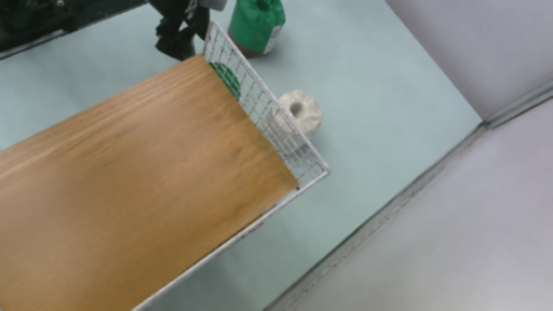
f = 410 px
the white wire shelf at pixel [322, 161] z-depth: 401 millimetres.
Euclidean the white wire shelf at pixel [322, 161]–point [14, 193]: 286 millimetres.
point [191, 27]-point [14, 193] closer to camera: Point [14, 193].
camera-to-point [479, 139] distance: 1138 millimetres.
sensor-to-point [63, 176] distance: 392 millimetres.
